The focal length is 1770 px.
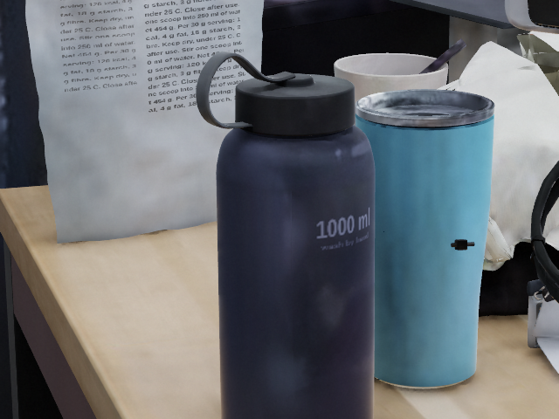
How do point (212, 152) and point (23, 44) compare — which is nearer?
point (212, 152)

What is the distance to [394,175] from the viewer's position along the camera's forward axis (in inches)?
42.58

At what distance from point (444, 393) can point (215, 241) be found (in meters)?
0.381

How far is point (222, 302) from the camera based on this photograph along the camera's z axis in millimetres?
1023

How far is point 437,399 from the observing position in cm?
110.6

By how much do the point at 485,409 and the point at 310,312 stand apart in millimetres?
158

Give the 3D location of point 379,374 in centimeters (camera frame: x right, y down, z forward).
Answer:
(6.4, 10.5, 113.1)

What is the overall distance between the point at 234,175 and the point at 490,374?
0.260m

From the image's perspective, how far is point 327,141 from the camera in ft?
3.225

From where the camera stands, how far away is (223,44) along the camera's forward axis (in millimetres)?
1479

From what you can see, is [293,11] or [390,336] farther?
[293,11]

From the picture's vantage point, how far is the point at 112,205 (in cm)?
145.3

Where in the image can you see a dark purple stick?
[453, 48]

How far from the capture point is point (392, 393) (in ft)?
3.665

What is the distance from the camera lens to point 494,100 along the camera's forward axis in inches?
48.93

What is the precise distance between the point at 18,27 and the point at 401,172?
859mm

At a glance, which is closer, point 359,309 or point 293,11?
point 359,309

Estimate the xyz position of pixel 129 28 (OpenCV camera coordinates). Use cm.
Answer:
(-12.1, -14.6, 142.7)
